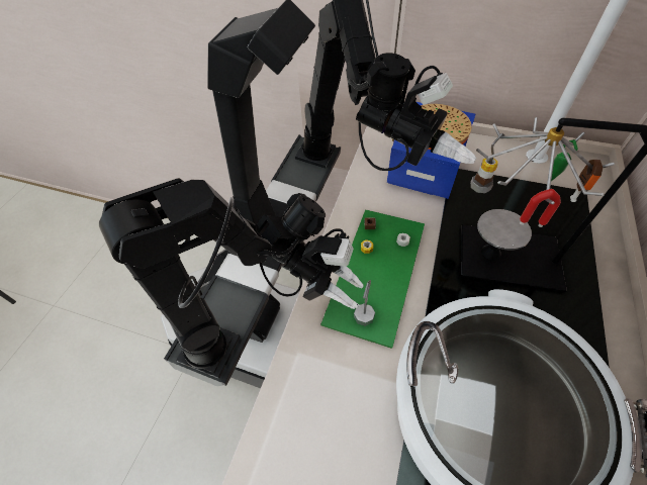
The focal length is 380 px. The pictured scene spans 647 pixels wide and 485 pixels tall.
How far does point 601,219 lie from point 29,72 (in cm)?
216.1

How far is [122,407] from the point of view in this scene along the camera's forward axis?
5.305 ft

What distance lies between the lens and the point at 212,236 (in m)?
0.493

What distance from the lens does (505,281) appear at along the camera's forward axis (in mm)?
823

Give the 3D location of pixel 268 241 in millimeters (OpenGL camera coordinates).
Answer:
(-87, 1, -608)

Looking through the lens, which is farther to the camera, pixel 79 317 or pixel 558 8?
pixel 79 317

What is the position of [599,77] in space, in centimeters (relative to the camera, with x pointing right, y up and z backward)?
(70.4, 42.1, -97.5)

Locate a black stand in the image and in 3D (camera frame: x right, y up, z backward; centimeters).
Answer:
(512, 241), at (38.2, 0.1, -77.6)

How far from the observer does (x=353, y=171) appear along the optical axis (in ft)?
3.481

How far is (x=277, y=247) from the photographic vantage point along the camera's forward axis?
65.6cm

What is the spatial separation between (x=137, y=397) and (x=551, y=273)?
163.4 centimetres

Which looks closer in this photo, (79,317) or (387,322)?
(387,322)

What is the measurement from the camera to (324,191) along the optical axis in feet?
5.375

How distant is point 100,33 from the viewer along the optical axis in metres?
1.362

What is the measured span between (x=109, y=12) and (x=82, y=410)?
5.071ft

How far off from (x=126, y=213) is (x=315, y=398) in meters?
0.466

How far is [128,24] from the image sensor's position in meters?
1.295

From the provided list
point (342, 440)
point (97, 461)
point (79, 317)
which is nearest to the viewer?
point (342, 440)
